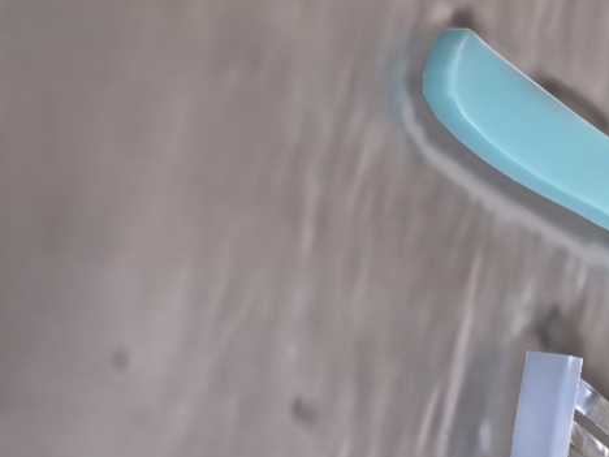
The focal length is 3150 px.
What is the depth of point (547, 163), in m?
0.569
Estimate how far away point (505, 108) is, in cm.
56.1
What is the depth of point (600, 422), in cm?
58.2
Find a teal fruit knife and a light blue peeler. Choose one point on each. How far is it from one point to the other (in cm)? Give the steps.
Teal fruit knife: at (557, 134), depth ≈ 57.1 cm
Light blue peeler: at (540, 414), depth ≈ 57.0 cm
Gap in the image plane ≈ 5.1 cm
Depth gap = 57.1 - 57.0 = 0.1 cm
Distance = sqrt(gap in the image plane^2 + depth gap^2) = sqrt(5.1^2 + 0.1^2) = 5.1 cm
